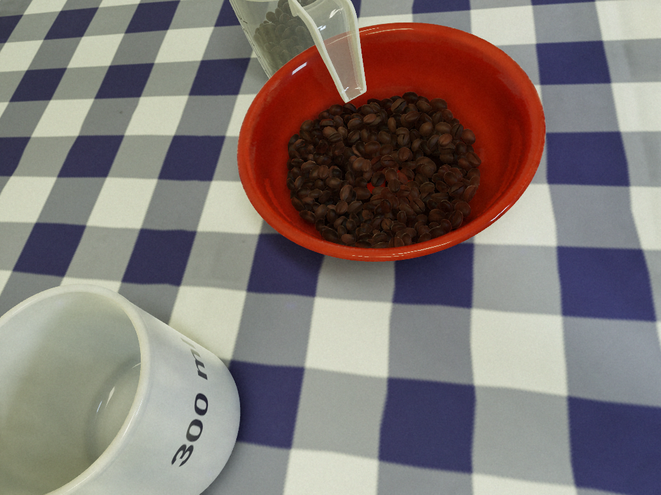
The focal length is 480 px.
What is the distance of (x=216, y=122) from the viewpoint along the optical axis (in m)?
0.361

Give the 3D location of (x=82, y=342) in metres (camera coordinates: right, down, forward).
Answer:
(-0.121, 0.046, 0.233)

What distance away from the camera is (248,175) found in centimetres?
25.7

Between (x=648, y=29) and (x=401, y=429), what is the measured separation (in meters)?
0.314

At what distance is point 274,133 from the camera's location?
0.964ft

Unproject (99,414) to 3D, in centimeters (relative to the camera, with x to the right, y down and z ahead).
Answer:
(-12.6, 9.1, 26.0)

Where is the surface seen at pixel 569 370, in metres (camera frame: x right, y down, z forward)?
(0.117, 0.061, 0.234)

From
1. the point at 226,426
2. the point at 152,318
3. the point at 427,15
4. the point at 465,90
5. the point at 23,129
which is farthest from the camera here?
the point at 23,129

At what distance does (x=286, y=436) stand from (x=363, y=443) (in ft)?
0.131

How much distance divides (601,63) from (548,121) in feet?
0.203

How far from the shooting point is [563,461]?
0.217 metres

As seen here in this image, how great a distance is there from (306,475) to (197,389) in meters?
0.073

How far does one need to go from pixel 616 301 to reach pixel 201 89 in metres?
0.324

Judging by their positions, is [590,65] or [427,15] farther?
[427,15]

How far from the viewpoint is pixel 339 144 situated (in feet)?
0.987

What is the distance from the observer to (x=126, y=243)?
322mm

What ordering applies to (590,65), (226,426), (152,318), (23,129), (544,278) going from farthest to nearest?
1. (23,129)
2. (590,65)
3. (544,278)
4. (226,426)
5. (152,318)

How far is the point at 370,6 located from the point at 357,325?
273 mm

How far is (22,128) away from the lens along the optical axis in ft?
1.309

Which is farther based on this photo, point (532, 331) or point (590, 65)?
point (590, 65)

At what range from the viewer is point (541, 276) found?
0.259 metres

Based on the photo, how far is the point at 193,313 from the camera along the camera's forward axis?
287 mm

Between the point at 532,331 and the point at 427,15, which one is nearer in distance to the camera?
the point at 532,331
